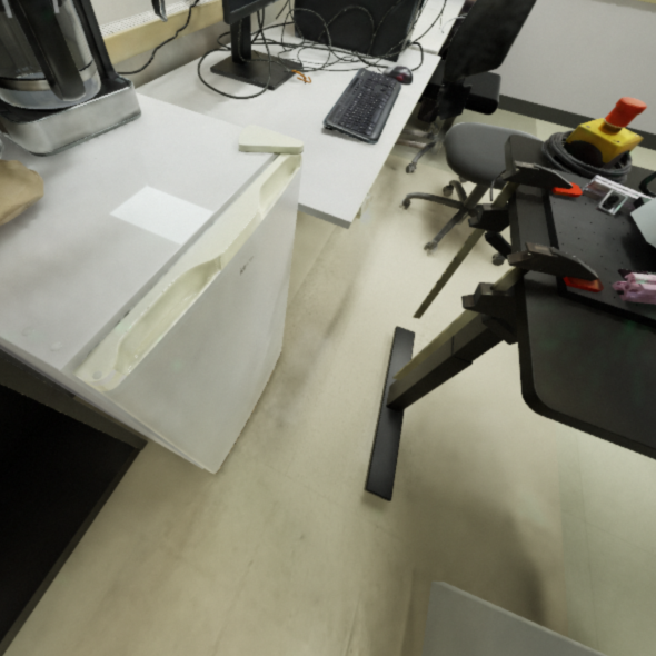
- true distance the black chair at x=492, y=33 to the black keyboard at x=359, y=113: 38.9 inches
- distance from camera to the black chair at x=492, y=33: 49.8 inches
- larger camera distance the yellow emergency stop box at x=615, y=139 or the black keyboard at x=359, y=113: The black keyboard
